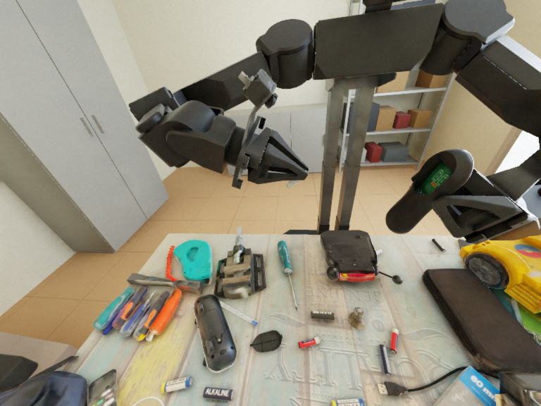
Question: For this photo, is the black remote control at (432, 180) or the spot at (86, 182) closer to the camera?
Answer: The black remote control at (432, 180).

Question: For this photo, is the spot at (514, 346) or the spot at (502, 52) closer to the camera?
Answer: The spot at (514, 346).

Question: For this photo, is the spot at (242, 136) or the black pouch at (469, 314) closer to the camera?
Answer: The spot at (242, 136).

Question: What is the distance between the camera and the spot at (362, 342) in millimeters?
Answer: 367 millimetres.

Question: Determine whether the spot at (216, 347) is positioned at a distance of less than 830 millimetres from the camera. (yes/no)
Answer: Yes.

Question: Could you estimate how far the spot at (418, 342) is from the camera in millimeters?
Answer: 359 millimetres.

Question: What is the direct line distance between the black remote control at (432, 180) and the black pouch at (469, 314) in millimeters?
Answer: 330 millimetres.

